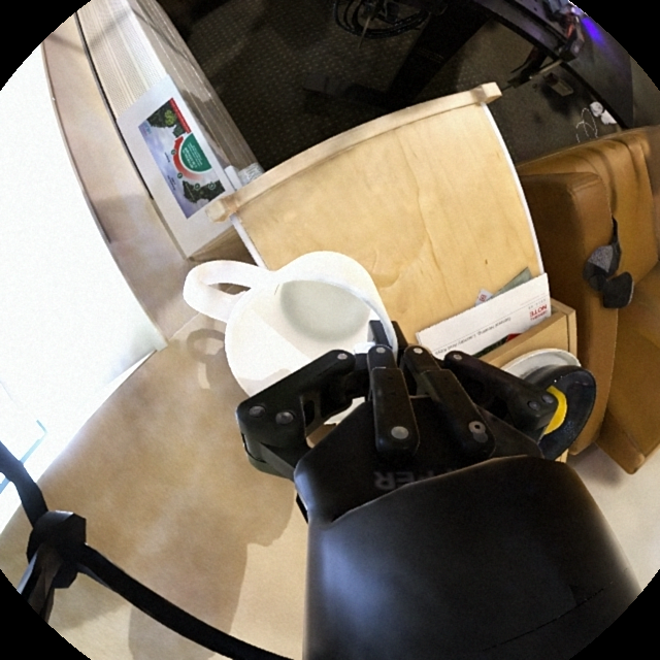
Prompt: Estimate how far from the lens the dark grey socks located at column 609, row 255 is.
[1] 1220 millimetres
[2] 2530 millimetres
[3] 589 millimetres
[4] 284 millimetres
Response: 4

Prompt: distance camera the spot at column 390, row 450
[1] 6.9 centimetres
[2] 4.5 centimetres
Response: 1

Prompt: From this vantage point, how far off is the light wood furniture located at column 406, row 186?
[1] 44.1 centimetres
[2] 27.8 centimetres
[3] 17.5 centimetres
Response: 2

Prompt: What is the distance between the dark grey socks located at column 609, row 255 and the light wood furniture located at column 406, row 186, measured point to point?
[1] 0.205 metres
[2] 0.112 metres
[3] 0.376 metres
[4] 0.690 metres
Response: 3

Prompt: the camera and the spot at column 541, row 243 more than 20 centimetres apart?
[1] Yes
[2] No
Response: 1

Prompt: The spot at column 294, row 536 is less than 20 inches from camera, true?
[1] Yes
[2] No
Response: 1

